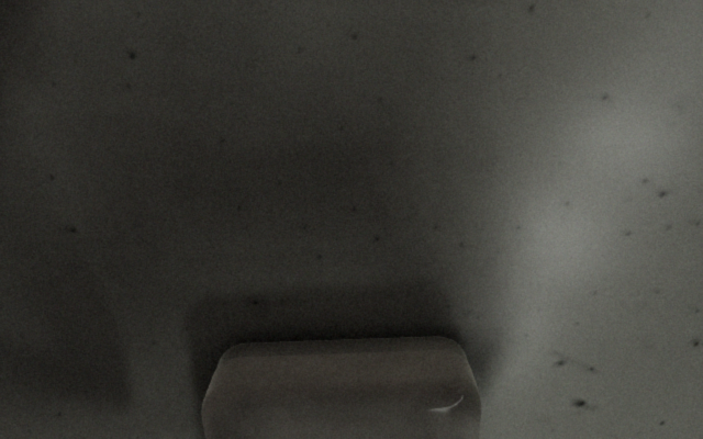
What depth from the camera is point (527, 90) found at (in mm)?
85

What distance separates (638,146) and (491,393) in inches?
2.44

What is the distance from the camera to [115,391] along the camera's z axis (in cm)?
11.0

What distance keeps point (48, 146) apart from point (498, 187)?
0.084 metres

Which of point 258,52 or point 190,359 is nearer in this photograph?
point 258,52

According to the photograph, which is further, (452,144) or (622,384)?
(622,384)

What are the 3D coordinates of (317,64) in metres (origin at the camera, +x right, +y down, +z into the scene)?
(-0.006, -0.027, 0.083)

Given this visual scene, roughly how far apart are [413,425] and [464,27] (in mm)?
73

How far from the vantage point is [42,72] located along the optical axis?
83 millimetres

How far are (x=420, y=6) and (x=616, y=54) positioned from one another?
0.115ft

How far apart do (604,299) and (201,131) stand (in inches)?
3.48

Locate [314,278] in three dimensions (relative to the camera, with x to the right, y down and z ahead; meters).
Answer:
(-0.008, 0.012, 0.099)

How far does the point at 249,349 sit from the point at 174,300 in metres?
0.019

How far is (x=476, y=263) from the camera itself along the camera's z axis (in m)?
0.098

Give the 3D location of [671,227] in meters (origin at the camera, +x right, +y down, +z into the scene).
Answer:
(0.064, 0.002, 0.096)

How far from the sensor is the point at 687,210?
9.4 centimetres

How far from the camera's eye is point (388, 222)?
0.311 ft

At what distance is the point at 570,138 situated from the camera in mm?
89

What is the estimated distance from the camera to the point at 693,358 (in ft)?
0.355

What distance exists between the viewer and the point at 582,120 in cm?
8.7
